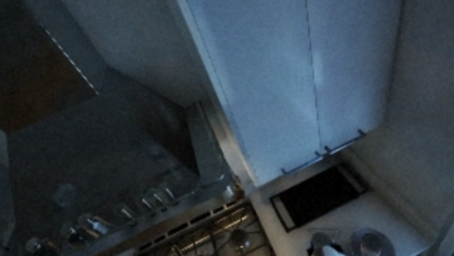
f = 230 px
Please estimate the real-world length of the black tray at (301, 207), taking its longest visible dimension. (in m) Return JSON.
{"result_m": 0.516}

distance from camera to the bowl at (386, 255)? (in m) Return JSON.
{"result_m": 1.071}

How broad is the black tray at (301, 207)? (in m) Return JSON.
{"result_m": 0.228}

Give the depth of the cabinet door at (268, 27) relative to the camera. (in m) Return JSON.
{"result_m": 0.617}

